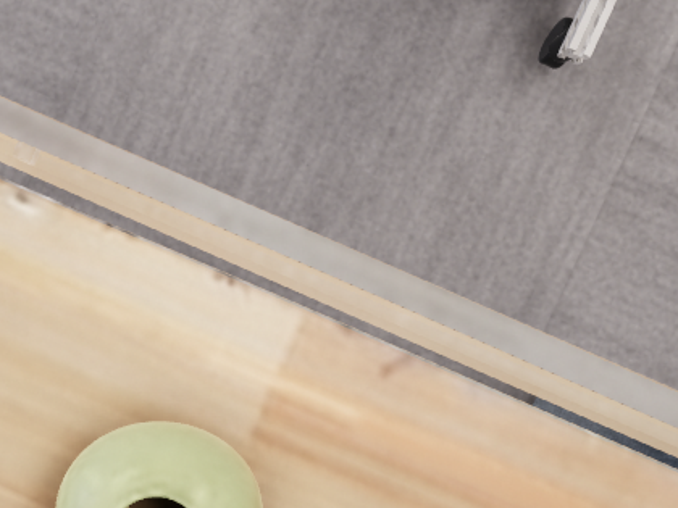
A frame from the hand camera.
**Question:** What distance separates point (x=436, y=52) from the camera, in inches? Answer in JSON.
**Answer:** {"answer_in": 29}

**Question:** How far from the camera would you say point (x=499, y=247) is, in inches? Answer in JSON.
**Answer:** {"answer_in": 29}

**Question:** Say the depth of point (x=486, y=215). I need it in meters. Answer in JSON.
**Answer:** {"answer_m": 0.74}

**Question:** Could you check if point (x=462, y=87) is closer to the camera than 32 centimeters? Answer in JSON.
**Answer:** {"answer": false}

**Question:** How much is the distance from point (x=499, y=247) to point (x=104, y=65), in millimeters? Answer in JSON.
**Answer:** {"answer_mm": 413}

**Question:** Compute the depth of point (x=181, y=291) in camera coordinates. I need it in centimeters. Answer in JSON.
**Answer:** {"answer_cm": 9}

